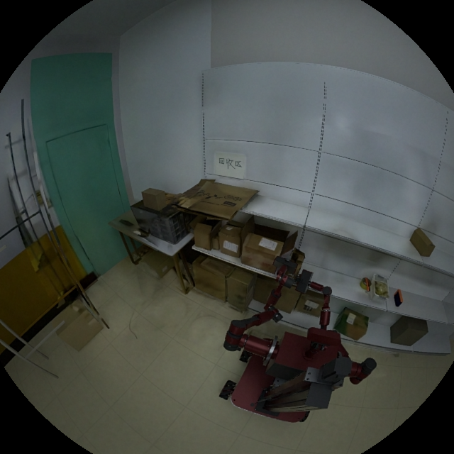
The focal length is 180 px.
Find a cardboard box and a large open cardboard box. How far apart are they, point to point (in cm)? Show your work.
Cardboard box: at (421, 240), depth: about 71.1 cm
Large open cardboard box: at (271, 246), depth: about 132.0 cm
Gap in the image plane: about 98.0 cm
Depth gap = 132.0 - 71.1 = 60.9 cm
Distance = sqrt(gap in the image plane^2 + depth gap^2) = sqrt(98.0^2 + 60.9^2) = 115.4 cm
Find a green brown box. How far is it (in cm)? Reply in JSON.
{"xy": [354, 328], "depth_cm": 120.2}
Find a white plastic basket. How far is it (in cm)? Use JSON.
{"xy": [378, 277], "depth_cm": 112.4}
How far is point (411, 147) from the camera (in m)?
0.632
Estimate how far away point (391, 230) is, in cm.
94.1
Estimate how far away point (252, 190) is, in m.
1.347
